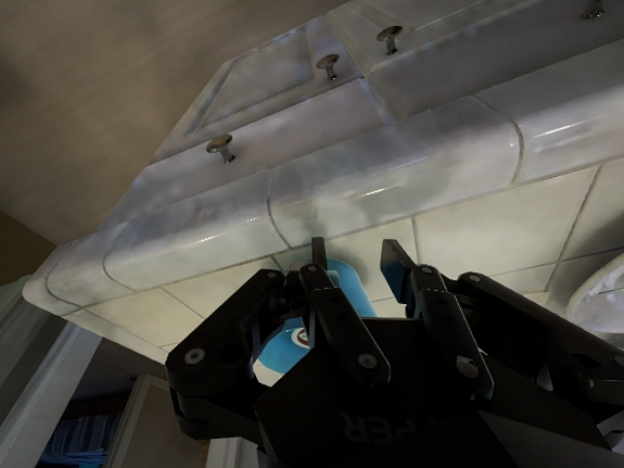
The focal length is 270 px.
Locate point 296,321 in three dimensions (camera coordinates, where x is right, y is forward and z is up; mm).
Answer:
(-10, 168, -55)

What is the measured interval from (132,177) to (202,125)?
3.311ft

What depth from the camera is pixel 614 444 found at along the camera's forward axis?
0.273 ft

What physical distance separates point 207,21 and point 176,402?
42.30 inches

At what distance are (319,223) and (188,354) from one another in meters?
0.13

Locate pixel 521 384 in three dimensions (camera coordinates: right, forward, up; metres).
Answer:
(0.057, 0.076, -0.041)

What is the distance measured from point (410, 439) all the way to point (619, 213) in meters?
0.26

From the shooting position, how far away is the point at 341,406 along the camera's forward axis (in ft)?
0.22

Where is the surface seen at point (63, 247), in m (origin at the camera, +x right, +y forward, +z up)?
(-0.259, 0.268, -0.014)

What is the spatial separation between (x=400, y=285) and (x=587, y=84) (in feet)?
0.52

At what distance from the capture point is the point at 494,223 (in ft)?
0.66

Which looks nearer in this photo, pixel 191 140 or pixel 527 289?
pixel 527 289

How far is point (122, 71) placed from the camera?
898 millimetres

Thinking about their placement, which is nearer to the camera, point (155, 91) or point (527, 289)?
point (527, 289)

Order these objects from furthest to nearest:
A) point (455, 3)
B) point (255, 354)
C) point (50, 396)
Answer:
1. point (50, 396)
2. point (455, 3)
3. point (255, 354)

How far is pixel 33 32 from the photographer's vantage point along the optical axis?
80.5cm

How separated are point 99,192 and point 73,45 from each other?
0.64 m

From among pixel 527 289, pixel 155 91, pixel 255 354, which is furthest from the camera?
pixel 155 91

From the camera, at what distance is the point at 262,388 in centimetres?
7.7

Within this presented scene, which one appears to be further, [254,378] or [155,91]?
[155,91]

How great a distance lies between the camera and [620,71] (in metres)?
0.15

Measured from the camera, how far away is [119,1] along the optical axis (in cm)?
76.9

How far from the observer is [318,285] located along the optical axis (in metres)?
0.11
